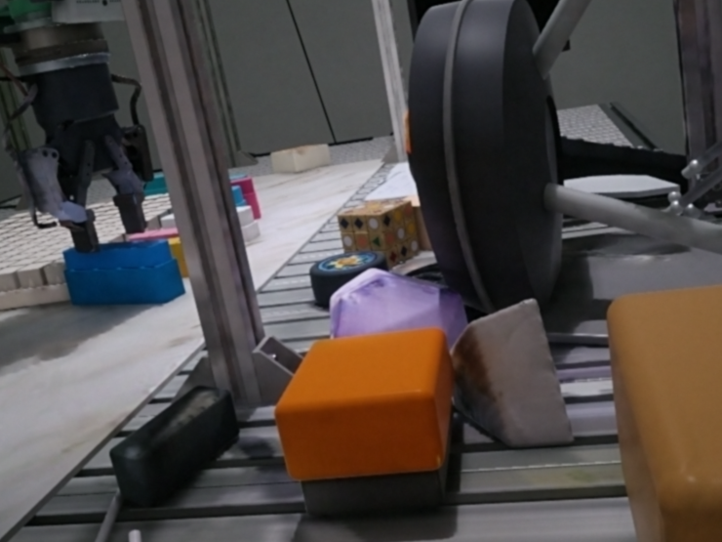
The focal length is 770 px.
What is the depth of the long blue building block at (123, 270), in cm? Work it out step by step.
True size ≈ 6.2 cm
Opposite edges: (122, 242), (126, 304)
Size in the image = sqrt((126 - 122)^2 + (304 - 242)^2) = 62 px
Distance from the camera = focal length * true size / size in the image = 770 * 6.2 / 62 = 77.0 cm
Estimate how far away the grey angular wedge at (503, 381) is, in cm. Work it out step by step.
True size ≈ 6.8 cm
Opposite edges: (486, 316), (521, 447)
Size in the image = sqrt((521 - 486)^2 + (447 - 316)^2) = 136 px
Distance from the camera = focal length * true size / size in the image = 770 * 6.8 / 136 = 38.5 cm
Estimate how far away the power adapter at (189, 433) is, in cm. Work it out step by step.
True size ≈ 7.7 cm
Opposite edges: (119, 486), (232, 402)
Size in the image = sqrt((232 - 119)^2 + (486 - 402)^2) = 141 px
Distance from the camera = focal length * true size / size in the image = 770 * 7.7 / 141 = 42.0 cm
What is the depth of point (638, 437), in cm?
23.4
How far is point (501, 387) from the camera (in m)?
0.39
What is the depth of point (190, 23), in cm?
45.7
